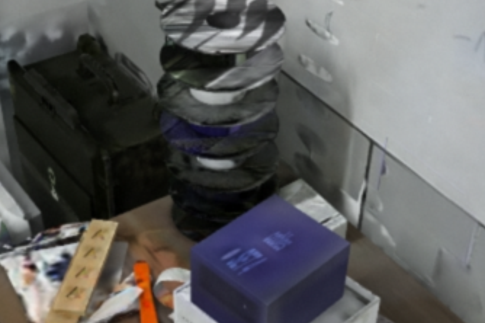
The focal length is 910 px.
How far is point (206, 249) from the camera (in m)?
1.273
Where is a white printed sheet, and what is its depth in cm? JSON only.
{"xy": [42, 287], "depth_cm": 154.1}
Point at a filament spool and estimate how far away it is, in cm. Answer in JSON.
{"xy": [198, 54], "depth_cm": 147.3}
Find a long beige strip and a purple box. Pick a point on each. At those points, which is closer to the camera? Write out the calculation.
Long beige strip: at (82, 272), depth ≈ 151.8 cm
Purple box: at (235, 281), depth ≈ 122.8 cm
Depths: 122.8 < 151.8
Answer: purple box
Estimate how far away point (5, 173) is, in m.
2.301
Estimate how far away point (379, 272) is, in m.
1.614
